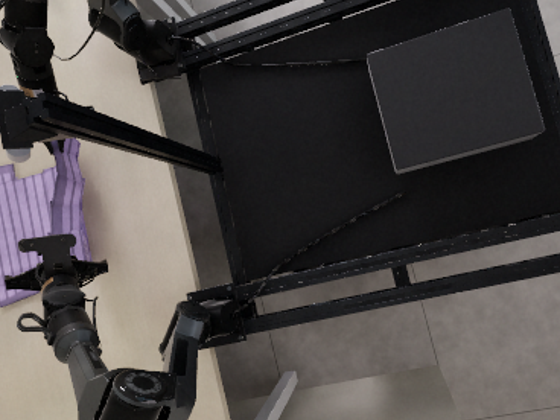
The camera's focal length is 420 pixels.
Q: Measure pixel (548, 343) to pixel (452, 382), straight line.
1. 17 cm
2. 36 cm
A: 2.
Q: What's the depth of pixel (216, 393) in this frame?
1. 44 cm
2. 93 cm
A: 2.
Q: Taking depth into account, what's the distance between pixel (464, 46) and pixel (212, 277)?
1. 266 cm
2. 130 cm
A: 2.
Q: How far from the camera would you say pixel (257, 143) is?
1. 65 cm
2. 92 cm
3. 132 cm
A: 2.
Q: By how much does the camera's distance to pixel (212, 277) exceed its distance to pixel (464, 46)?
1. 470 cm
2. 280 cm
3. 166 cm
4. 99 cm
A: 4.
